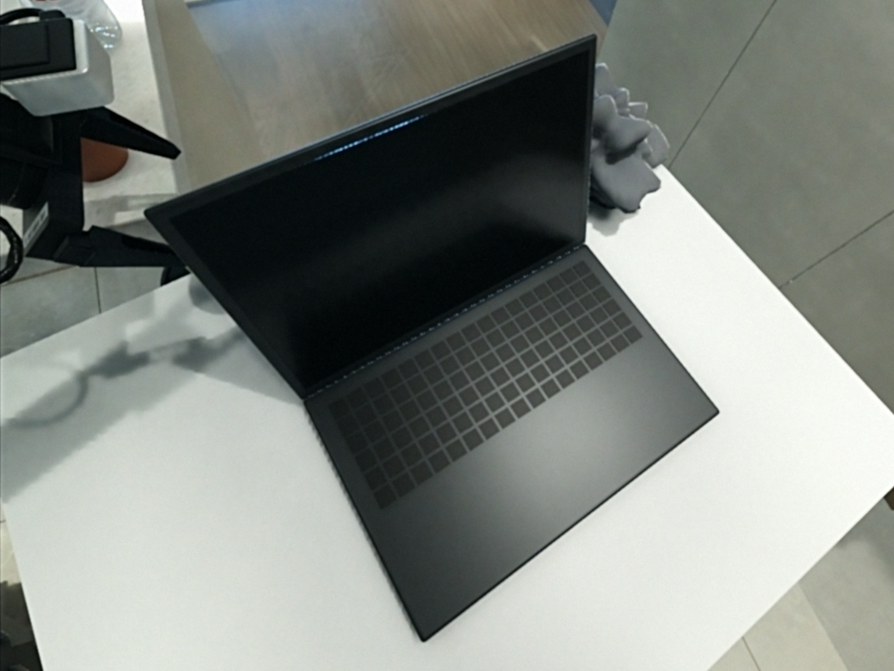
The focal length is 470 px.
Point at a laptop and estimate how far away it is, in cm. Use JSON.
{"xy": [532, 430], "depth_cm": 47.1}
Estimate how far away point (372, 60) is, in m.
1.713
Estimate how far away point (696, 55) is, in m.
0.981
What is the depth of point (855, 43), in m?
0.698
